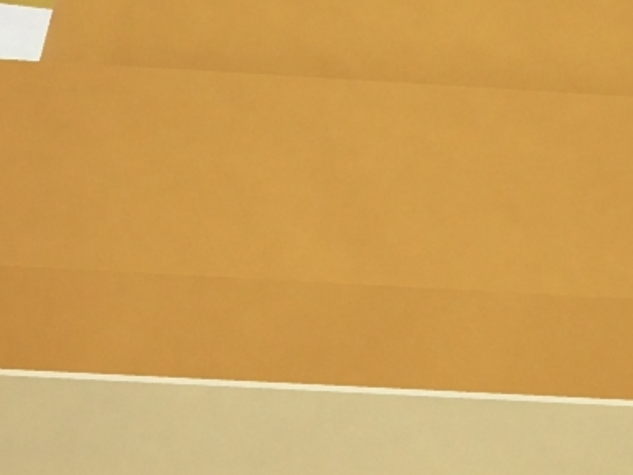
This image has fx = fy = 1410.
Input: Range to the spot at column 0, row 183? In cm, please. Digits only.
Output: 6.3
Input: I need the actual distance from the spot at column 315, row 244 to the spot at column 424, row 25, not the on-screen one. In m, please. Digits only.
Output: 0.053
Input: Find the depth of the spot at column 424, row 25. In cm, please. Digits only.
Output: 11.0
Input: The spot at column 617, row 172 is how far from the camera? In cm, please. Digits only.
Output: 6.4
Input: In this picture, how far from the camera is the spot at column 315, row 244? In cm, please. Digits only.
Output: 6.1
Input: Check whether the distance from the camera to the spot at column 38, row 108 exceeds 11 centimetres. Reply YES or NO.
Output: NO
